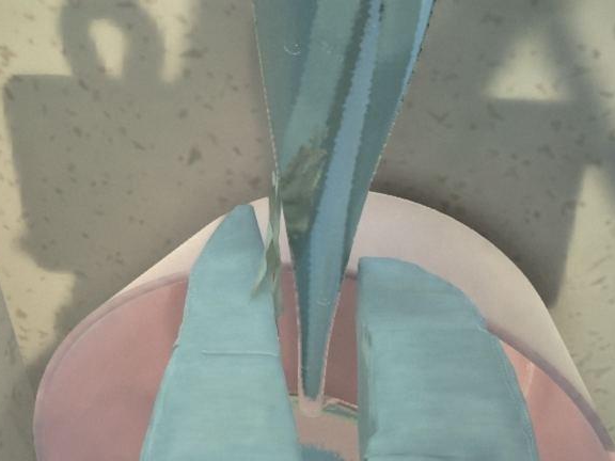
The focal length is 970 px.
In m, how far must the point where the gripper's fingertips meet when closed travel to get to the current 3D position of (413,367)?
0.040

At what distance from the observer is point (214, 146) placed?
8.21 inches

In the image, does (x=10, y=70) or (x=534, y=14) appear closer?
(x=534, y=14)

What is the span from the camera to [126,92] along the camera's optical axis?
205 millimetres

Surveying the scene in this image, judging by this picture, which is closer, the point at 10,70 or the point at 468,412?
the point at 468,412

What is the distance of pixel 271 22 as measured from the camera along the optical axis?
9.6cm

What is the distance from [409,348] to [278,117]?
0.029m

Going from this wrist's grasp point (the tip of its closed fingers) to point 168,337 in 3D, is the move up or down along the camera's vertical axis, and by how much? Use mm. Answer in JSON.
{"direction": "down", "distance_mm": 20}

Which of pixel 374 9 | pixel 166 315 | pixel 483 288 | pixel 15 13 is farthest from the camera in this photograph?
pixel 166 315

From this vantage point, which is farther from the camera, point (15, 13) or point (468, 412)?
point (15, 13)

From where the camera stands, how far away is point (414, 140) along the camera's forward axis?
198mm

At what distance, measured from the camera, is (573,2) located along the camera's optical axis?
0.175 metres

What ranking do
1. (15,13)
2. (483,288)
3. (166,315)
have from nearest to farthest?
(483,288), (15,13), (166,315)

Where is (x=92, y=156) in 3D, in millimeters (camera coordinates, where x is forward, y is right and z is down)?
(216, -48, -17)

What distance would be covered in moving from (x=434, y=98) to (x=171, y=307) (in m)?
0.081

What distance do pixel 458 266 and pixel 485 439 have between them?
85mm

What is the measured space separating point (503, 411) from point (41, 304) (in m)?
0.176

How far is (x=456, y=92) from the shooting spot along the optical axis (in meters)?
0.190

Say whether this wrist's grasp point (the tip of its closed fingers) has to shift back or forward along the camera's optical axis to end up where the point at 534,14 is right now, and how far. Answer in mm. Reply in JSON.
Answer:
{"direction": "forward", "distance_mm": 43}

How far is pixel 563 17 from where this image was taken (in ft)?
0.581

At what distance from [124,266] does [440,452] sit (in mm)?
155

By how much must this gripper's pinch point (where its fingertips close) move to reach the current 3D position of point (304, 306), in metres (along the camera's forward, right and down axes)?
(0.004, -0.002, 0.006)

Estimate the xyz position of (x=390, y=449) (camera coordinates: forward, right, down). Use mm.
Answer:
(89, 8, 20)

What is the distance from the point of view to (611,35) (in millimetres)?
177

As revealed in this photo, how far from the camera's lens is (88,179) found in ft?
0.723

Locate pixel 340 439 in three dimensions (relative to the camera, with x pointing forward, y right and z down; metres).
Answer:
(0.219, 0.007, 0.047)
